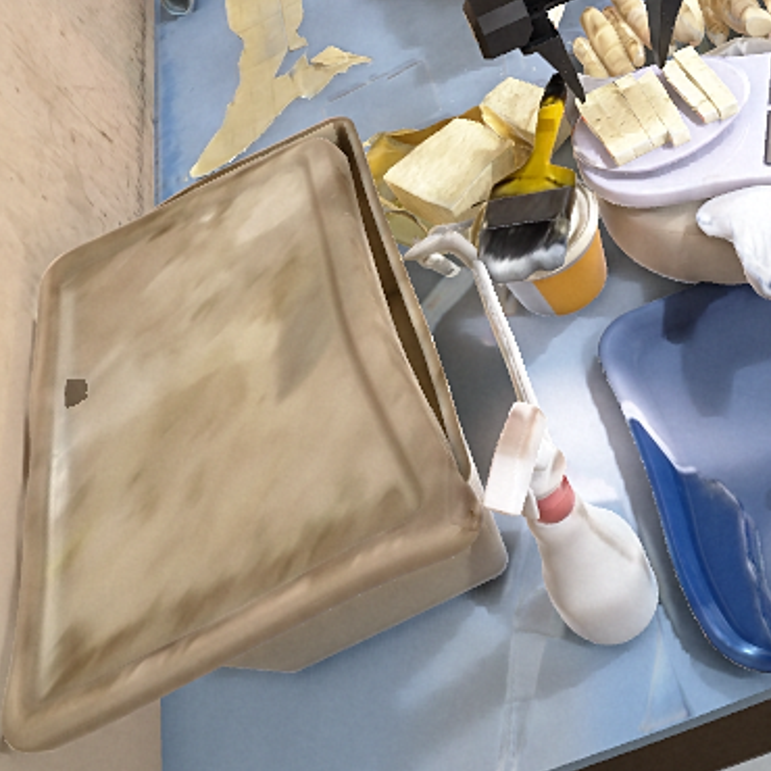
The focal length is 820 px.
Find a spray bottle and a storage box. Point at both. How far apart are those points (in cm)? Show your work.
Spray bottle: pixel (592, 569), depth ≈ 50.0 cm
Storage box: pixel (192, 409), depth ≈ 56.7 cm
Gap across the image ≈ 28.5 cm
Depth gap = 56.7 − 50.0 = 6.7 cm
Distance = √(gap across the image² + depth gap²) = √(28.5² + 6.7²) = 29.3 cm
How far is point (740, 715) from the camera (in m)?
1.048
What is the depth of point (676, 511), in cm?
58.5
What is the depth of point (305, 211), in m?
0.641
